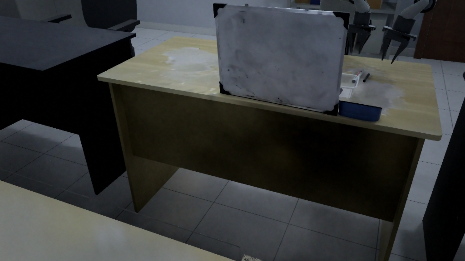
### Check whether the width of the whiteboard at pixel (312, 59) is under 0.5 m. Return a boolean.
true

